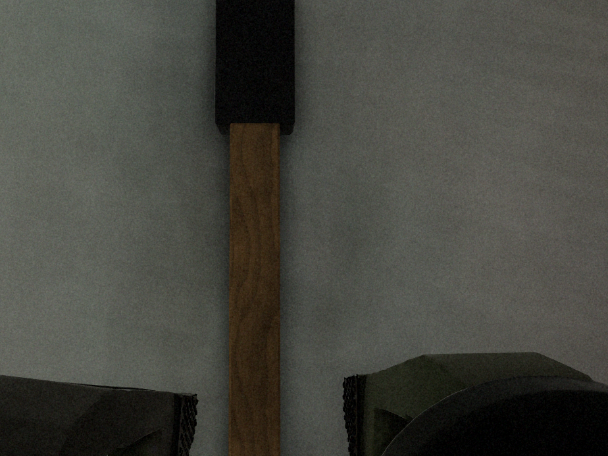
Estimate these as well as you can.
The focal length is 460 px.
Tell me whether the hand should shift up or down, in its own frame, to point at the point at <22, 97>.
up
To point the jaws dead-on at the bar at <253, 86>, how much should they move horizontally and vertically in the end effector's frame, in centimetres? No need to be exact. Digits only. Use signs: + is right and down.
(-1, -10)
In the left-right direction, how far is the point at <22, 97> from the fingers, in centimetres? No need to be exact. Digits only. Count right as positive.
-9
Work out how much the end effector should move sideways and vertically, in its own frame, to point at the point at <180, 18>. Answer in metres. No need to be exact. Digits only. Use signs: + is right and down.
(-0.03, -0.13)
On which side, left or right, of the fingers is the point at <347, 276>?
right
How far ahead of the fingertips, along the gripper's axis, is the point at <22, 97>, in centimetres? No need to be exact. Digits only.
3
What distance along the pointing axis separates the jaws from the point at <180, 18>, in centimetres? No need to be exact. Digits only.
3
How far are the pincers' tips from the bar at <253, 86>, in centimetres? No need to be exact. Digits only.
10
